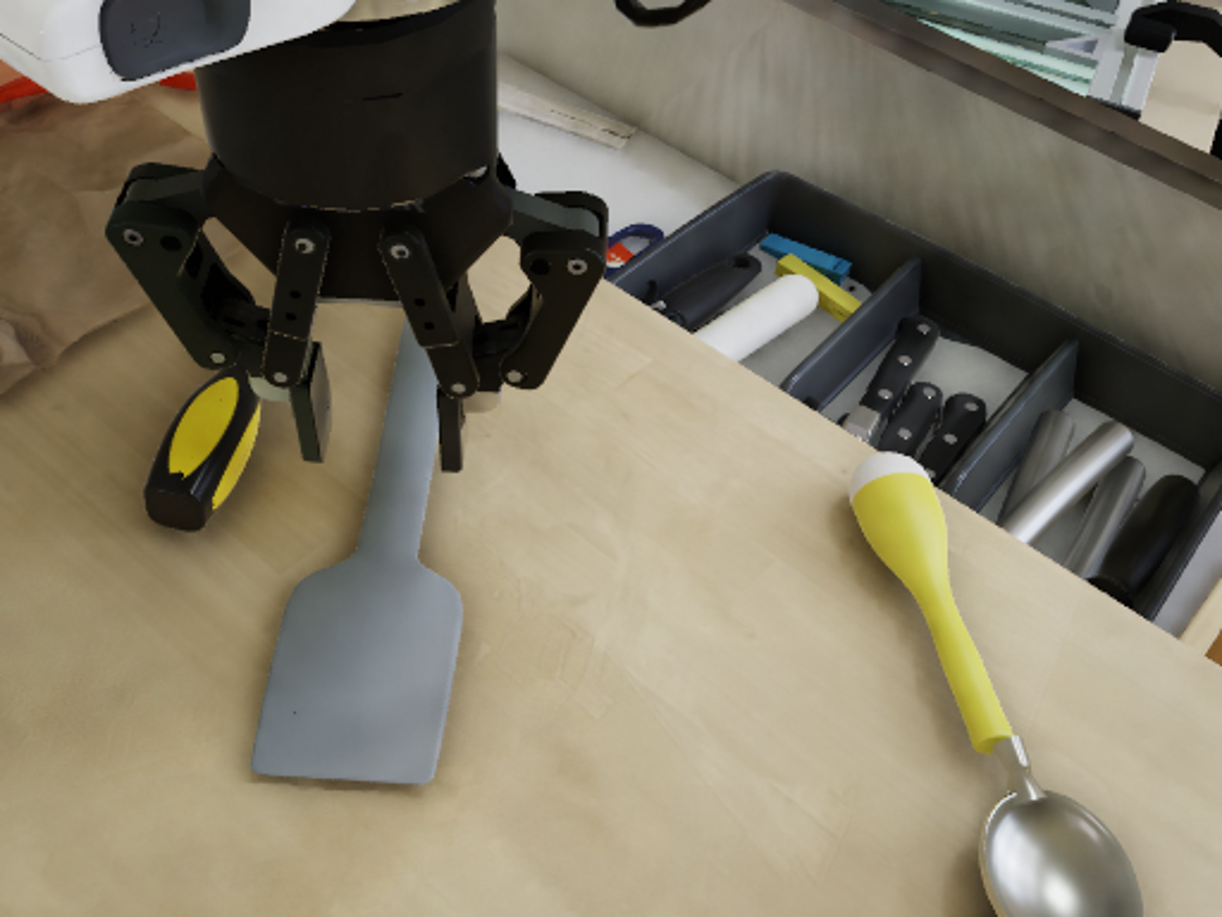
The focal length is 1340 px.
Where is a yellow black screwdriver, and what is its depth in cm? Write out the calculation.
Location: (175, 481)
Edges: (167, 428), (243, 466)
Apparent size = sqrt((243 - 167)**2 + (466 - 428)**2) = 85 px
Actual size ~ 2.8 cm
Distance = focal length * actual size / apparent size = 1340 * 2.8 / 85 = 44.1 cm
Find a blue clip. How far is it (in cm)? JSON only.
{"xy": [831, 263], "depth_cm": 83.8}
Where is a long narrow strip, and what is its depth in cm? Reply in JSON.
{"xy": [602, 122], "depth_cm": 95.2}
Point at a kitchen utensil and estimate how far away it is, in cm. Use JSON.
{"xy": [1056, 502], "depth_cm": 68.1}
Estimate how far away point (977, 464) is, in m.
0.706
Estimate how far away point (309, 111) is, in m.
0.304
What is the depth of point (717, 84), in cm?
88.4
